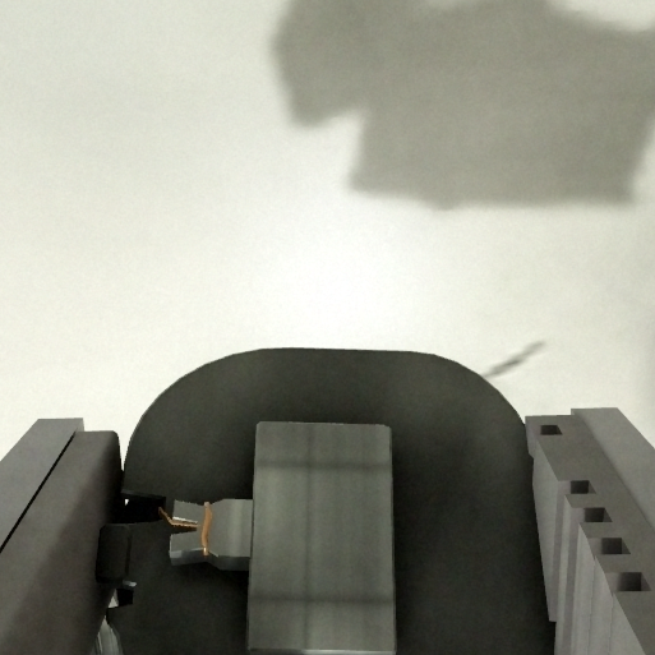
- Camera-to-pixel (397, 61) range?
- About 114 millimetres
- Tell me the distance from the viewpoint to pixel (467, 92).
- About 117 millimetres
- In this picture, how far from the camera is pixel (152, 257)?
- About 134 millimetres
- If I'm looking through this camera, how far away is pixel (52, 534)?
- About 61 millimetres
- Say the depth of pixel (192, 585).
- About 69 millimetres
